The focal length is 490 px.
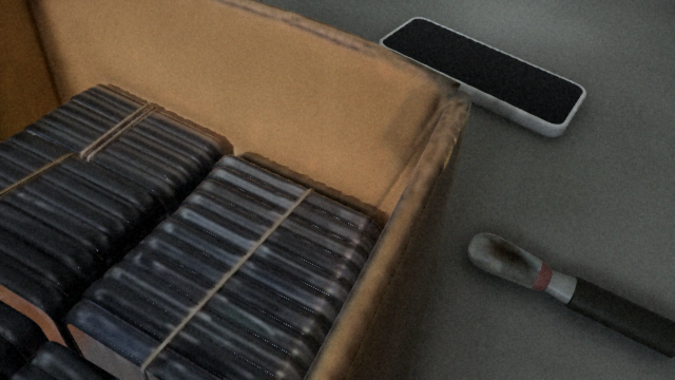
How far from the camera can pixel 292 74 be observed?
20.4 cm

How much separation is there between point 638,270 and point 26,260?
1.044 ft

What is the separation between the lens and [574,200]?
1.088 ft

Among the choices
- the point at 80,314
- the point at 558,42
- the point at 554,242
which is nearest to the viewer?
the point at 80,314

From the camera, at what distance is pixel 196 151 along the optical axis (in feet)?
0.77

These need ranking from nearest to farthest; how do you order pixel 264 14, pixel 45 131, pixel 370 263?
pixel 370 263 → pixel 264 14 → pixel 45 131

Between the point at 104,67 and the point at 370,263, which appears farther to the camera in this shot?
the point at 104,67

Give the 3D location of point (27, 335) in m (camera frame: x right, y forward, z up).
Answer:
(-0.108, 0.172, -0.051)

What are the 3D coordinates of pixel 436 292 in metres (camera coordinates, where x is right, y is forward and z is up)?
(0.054, 0.266, -0.056)

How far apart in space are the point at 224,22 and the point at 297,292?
11.6cm

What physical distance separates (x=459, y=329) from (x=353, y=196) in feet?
0.30

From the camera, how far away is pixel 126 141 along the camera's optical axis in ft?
0.77

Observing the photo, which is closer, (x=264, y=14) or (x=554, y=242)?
(x=264, y=14)

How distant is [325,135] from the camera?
0.709ft

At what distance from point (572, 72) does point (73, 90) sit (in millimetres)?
410

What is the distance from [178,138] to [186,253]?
0.234 ft

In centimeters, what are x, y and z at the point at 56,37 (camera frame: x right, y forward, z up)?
(-15.2, 26.4, 8.2)

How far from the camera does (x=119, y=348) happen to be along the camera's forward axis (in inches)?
6.41

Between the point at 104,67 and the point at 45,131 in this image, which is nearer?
the point at 45,131

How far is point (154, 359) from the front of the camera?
162mm

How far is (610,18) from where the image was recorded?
54.8cm

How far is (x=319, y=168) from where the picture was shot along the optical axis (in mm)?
231

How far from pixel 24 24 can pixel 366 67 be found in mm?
192
